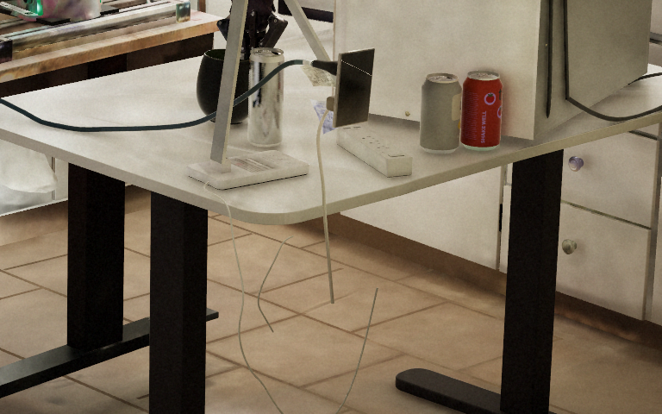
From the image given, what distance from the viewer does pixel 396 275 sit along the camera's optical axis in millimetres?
5974

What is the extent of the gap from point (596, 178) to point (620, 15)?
3.196ft

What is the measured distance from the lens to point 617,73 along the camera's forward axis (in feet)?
15.089

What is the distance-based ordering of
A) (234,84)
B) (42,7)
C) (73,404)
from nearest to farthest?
1. (234,84)
2. (42,7)
3. (73,404)

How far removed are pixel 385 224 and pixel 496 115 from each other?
1754mm

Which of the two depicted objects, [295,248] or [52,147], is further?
[295,248]

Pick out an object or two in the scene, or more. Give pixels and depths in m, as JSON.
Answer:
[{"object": "white desk lamp", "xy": [265, 166], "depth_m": 4.110}, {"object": "gray can", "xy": [449, 94], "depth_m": 4.223}, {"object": "black cable", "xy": [33, 117], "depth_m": 4.361}, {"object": "red can", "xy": [473, 116], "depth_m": 4.262}]

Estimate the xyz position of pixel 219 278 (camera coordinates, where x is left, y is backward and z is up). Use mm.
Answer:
(253, -5922, -161)

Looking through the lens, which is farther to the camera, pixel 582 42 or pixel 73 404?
pixel 73 404

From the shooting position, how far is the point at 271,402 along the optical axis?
17.104ft

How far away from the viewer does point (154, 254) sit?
430.4cm

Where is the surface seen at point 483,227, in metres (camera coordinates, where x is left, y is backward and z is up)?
(-0.336, -5.772, -0.045)

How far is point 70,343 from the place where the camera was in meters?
5.065

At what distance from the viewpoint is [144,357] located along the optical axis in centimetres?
543.0

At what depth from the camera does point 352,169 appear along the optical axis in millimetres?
4161

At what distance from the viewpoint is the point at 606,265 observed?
551.8 centimetres

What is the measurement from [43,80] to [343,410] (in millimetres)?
931

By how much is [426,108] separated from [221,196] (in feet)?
1.392
